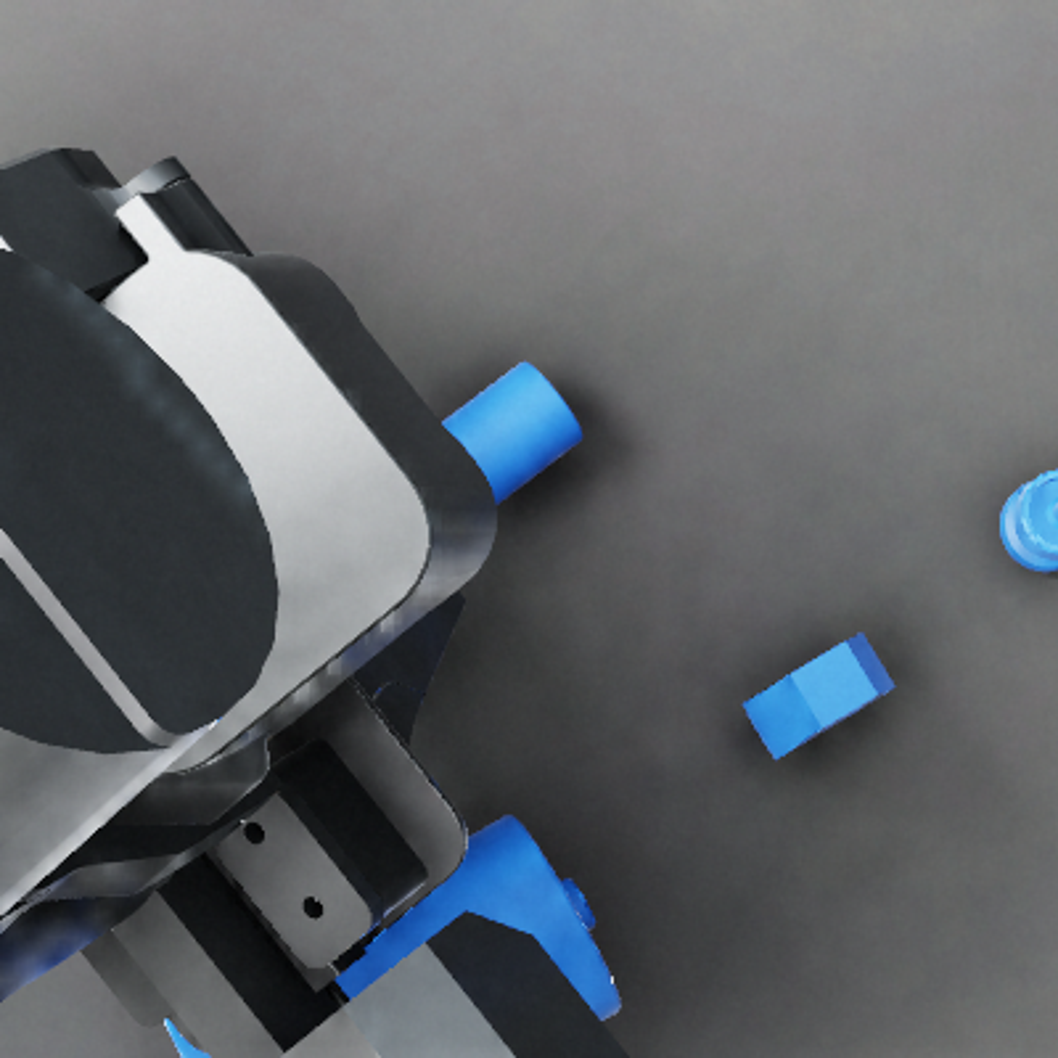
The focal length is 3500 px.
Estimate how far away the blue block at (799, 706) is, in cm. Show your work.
Real size ≈ 2.1 cm
Edges: (757, 732), (877, 660)
Apparent size = √((877 - 757)² + (732 - 660)²) = 140 px
Distance from the camera = focal length · real size / apparent size = 3500 · 2.1 / 140 = 52.5 cm
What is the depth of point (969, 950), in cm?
54.0
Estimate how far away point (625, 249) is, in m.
0.548
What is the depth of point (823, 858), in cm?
53.8
